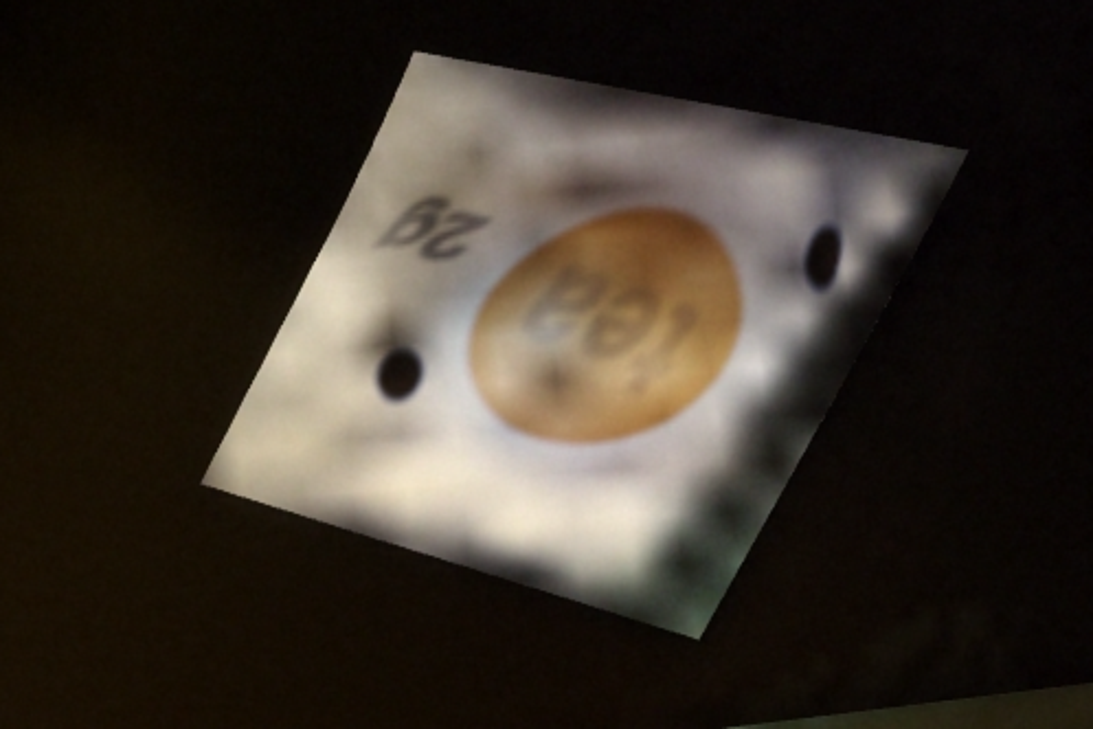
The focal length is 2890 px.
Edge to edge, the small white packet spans 8.2 centimeters.
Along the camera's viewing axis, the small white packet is 44.5 centimeters out.
